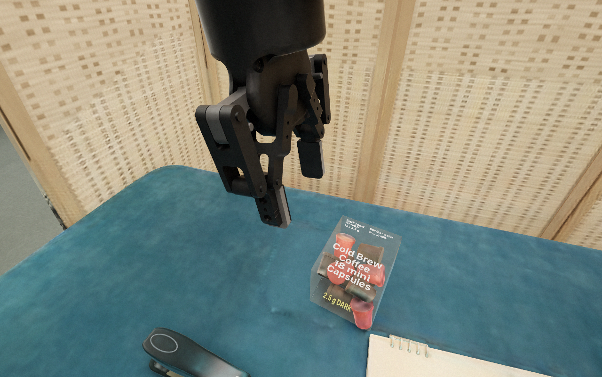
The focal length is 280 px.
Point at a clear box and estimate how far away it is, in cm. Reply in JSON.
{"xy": [344, 282], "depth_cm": 33.4}
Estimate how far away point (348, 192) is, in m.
0.879
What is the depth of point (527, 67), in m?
0.570
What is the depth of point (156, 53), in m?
0.636
